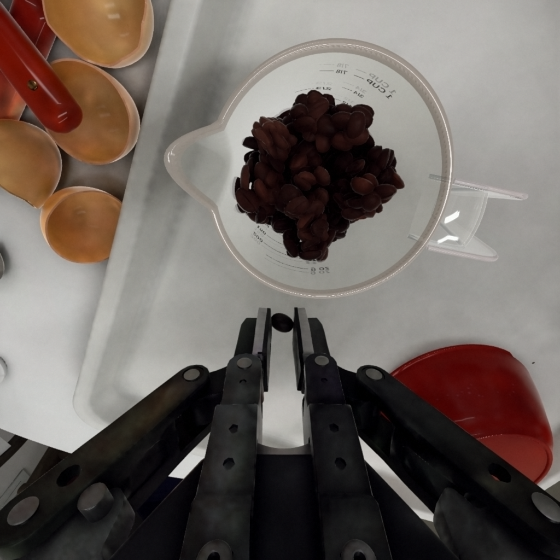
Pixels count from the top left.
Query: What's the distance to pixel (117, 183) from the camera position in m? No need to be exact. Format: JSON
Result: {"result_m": 0.18}
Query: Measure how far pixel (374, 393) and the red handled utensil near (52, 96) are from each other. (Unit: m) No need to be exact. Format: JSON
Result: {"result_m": 0.17}
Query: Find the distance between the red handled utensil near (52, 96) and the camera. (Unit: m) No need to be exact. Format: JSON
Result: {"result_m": 0.12}
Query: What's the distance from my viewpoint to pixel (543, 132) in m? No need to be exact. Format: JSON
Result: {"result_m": 0.16}
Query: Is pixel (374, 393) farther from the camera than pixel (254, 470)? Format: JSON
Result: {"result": true}
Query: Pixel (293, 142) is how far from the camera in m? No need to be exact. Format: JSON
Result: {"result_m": 0.12}
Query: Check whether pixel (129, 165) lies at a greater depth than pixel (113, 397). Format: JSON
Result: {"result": false}
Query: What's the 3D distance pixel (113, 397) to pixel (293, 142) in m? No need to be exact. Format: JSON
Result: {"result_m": 0.25}
